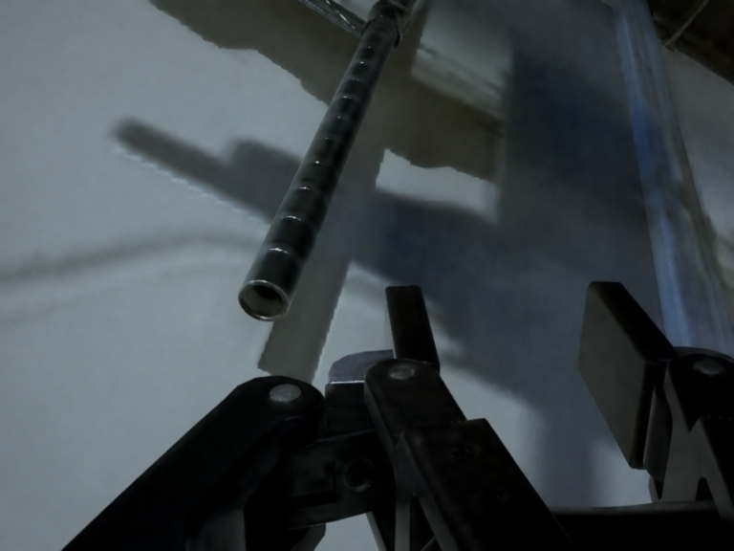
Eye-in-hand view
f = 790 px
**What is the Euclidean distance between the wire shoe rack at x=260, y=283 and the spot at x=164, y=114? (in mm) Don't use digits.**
One hundred seventy-one millimetres

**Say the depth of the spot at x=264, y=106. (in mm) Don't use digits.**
Four hundred ninety-nine millimetres

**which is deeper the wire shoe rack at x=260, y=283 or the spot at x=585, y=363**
The wire shoe rack at x=260, y=283

